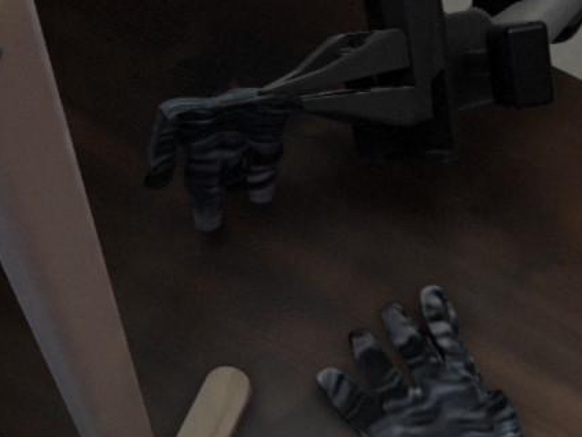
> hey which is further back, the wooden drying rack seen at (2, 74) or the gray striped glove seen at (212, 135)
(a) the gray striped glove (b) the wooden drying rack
a
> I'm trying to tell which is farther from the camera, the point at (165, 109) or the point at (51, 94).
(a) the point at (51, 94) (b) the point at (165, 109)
b
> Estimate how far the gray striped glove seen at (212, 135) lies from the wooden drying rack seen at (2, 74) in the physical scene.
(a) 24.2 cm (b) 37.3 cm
b
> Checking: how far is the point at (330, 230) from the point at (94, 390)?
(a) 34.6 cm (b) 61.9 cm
a
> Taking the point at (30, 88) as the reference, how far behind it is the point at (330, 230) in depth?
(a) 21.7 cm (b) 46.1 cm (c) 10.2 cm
b
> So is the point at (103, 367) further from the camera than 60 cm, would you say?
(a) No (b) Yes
a
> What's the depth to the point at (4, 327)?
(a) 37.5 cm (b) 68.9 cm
b
